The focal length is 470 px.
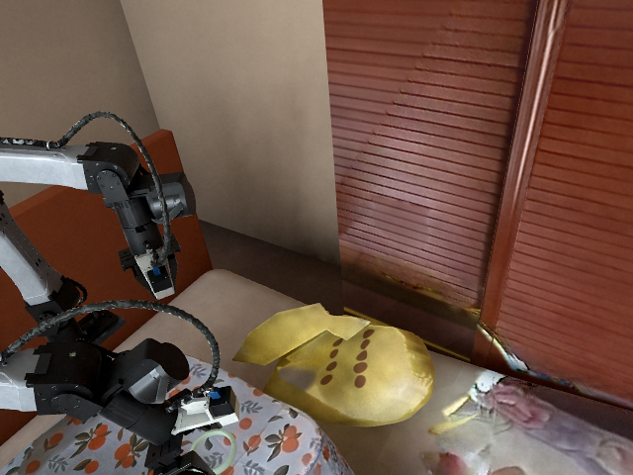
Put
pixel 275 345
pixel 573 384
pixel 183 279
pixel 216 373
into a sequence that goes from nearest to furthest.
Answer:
pixel 216 373 → pixel 275 345 → pixel 573 384 → pixel 183 279

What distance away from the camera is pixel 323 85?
179.2cm

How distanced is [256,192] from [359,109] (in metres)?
1.37

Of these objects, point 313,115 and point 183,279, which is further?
point 313,115

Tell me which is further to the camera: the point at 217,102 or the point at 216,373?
the point at 217,102

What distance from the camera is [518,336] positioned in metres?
1.13

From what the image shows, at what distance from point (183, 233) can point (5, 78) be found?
1.04m

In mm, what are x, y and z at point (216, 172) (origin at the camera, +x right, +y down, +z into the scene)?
(-525, -339, 2460)

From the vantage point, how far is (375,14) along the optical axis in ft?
3.01

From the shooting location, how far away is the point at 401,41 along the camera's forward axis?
36.19 inches

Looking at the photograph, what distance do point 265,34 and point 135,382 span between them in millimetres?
1550

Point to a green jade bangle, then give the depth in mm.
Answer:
(232,455), 710 mm

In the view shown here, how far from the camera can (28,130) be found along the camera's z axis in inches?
77.24

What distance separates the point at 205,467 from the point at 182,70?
1923 mm

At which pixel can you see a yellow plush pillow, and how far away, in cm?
[374,388], 93.5 cm

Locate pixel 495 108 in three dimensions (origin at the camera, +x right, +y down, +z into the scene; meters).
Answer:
(0.337, -0.244, 0.888)

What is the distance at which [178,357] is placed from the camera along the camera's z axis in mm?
630

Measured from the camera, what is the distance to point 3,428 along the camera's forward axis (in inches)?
46.39

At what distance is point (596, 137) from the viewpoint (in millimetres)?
789
